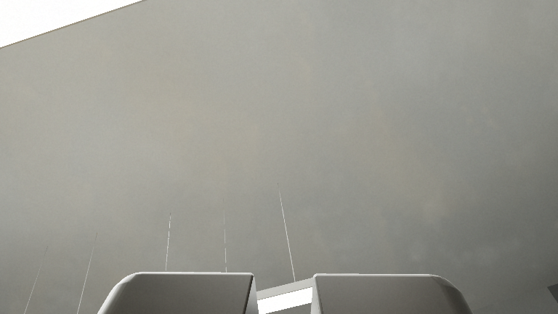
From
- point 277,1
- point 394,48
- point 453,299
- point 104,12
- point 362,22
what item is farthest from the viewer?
point 394,48

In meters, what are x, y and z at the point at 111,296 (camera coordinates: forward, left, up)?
(0.050, 0.023, -0.019)

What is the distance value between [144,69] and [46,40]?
42.9 cm

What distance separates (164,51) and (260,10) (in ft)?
1.658

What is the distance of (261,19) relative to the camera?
68.17 inches

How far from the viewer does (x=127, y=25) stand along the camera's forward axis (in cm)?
166.4

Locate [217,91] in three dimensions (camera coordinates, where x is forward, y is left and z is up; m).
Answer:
(1.987, 0.334, 0.353)

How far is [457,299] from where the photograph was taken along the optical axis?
0.155ft

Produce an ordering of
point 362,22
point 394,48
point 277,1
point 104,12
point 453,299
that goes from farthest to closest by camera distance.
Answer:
point 394,48, point 362,22, point 277,1, point 104,12, point 453,299

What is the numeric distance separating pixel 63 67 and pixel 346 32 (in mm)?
1394

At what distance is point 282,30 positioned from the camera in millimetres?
1782

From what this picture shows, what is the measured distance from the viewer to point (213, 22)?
67.35 inches

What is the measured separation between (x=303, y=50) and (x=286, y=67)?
0.125 metres

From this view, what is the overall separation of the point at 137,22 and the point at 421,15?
1365mm

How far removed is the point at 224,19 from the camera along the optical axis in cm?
170.7

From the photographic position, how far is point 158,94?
1.949 meters

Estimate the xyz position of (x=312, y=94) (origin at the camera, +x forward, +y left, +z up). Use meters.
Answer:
(2.084, -0.188, 0.358)

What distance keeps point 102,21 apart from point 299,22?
0.902 meters

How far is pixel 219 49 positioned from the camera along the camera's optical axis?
1.812 meters

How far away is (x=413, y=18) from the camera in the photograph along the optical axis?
183.3 cm

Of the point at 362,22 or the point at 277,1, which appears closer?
the point at 277,1

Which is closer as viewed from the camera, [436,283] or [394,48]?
[436,283]

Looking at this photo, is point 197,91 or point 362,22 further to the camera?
point 197,91
